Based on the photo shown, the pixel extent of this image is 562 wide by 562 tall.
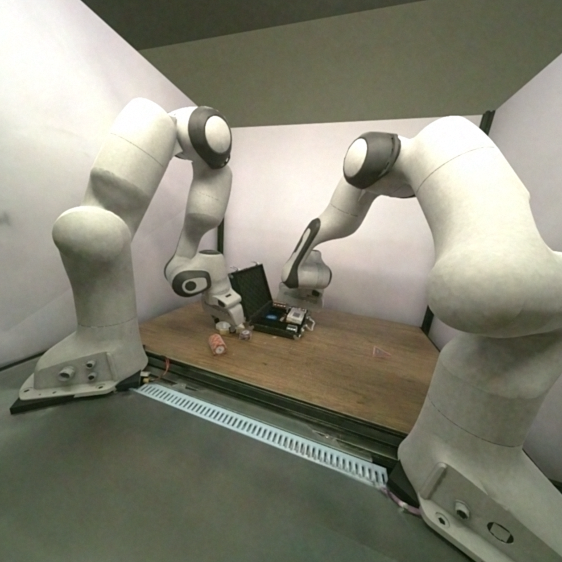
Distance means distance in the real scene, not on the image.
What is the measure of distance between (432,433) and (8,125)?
41.04 inches

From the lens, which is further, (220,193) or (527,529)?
(220,193)

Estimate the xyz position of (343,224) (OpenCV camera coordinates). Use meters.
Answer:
(0.171, -0.156, 0.569)

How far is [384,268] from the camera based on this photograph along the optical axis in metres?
1.070

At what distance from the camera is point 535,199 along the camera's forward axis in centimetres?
56.9

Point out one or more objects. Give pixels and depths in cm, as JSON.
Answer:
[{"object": "black poker case", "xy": [249, 288], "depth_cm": 89.4}]

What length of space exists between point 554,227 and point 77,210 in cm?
102.0

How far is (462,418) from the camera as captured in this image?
280 mm

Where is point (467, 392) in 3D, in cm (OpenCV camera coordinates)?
(25.0, 15.0, 27.5)

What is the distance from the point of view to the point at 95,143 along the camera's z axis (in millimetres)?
625

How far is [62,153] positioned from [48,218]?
0.181 m

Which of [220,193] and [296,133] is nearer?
[220,193]

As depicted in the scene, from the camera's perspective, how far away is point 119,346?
1.540 feet

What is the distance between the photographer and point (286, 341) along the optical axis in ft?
2.500

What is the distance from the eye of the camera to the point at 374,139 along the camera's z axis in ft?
1.258

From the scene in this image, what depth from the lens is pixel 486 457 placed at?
26.8cm

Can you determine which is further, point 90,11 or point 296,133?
point 296,133

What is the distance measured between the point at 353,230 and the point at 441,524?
57.2cm
